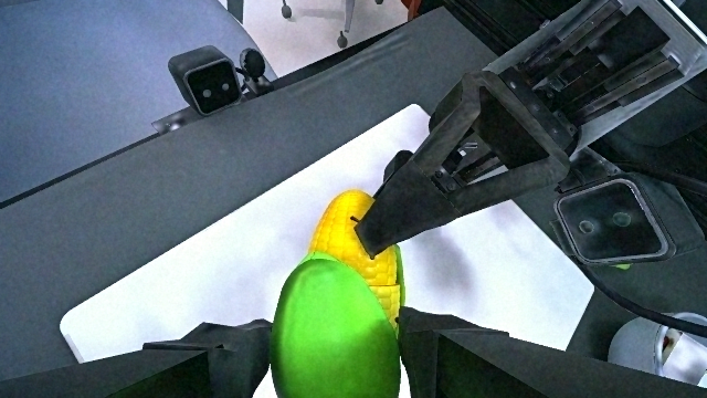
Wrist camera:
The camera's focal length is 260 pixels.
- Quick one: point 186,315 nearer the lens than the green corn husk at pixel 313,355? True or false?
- false
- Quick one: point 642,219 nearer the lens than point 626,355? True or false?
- true
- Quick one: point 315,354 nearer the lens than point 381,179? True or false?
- true
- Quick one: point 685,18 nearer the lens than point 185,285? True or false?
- true
